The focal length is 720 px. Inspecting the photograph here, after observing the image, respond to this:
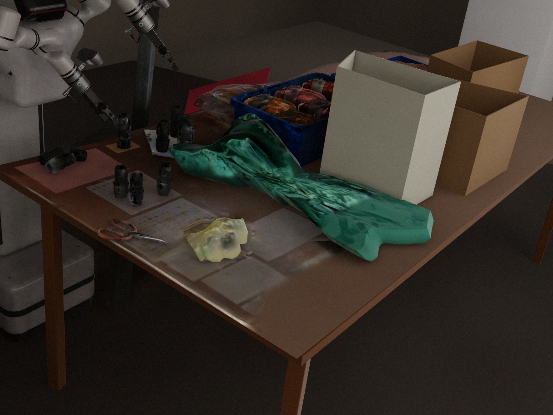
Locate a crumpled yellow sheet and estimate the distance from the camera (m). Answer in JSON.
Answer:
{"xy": [222, 239], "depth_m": 1.919}

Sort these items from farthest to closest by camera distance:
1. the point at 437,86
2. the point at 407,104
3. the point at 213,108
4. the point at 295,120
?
the point at 213,108, the point at 295,120, the point at 437,86, the point at 407,104

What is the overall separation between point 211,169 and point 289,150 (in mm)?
266

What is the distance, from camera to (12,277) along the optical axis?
2.578 metres

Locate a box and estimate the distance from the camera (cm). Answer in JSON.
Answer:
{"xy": [385, 118], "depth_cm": 217.6}

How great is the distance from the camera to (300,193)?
218.1 centimetres

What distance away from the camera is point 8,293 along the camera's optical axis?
2538mm

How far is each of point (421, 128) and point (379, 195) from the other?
24.9 cm

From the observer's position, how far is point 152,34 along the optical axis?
2186 millimetres

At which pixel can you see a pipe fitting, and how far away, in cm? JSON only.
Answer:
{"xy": [65, 160], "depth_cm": 225.2}

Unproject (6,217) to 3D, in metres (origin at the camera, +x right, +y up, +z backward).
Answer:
(-0.982, -0.036, -2.624)

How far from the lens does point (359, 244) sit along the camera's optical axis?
199.3cm

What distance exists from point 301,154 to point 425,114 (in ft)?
1.602

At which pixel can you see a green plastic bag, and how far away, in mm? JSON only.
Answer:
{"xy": [254, 166], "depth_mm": 2278}

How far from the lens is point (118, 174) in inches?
82.95

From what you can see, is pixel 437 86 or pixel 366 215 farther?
pixel 437 86

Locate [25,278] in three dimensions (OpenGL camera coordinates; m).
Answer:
(-0.897, -0.255, -2.580)

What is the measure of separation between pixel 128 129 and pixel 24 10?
50.6 centimetres

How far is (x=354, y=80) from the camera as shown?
2197mm

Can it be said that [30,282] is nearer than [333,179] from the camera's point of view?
No

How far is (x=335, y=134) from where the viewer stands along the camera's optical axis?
7.559ft
